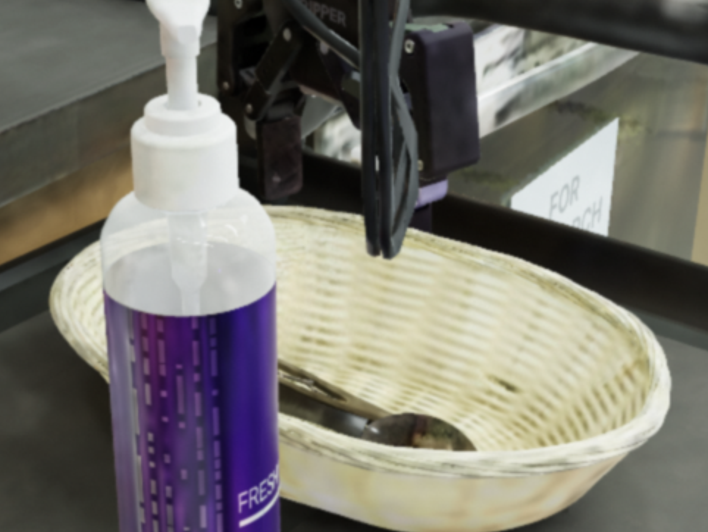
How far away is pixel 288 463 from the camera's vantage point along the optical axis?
515mm

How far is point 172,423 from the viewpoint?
0.417 meters

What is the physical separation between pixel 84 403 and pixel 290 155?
0.562 ft

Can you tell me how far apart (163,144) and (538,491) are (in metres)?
0.191

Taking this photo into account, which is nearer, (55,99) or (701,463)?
(701,463)

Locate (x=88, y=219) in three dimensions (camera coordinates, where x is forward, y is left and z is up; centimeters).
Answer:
(91.1, 15.4, 2.7)

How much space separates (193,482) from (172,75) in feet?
0.363

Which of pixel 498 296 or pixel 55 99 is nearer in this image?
pixel 498 296

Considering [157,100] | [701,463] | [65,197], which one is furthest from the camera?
[65,197]

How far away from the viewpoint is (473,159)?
0.636 metres

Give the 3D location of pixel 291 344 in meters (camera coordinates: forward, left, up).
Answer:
(0.643, 0.026, -0.032)

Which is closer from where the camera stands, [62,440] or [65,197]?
[62,440]

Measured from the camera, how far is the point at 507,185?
4.026ft

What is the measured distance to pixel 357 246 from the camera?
64.2cm

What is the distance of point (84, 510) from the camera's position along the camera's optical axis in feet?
1.813

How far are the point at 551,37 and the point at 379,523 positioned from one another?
0.758m

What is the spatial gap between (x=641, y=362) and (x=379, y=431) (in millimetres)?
97

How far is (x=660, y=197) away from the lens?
1564mm

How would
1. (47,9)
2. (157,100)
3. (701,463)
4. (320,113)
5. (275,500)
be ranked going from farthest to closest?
1. (47,9)
2. (320,113)
3. (701,463)
4. (275,500)
5. (157,100)

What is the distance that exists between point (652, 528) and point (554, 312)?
3.76 inches

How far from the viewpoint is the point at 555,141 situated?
1291mm

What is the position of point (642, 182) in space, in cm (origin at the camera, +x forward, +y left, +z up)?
(150.6, -27.8, 8.0)

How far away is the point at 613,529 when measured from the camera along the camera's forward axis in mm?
545
